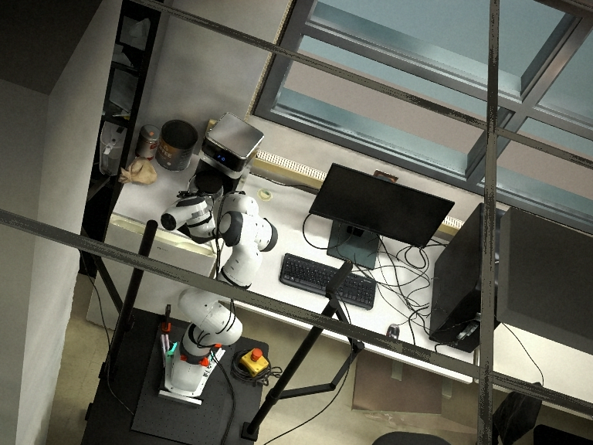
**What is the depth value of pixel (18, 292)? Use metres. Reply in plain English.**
1.94 m, roughly.

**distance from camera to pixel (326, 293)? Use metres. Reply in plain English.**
About 3.20 m from the camera.

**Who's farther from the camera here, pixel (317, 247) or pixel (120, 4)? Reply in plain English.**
Looks like pixel (317, 247).

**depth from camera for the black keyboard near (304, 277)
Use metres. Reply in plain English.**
That's 3.81 m.

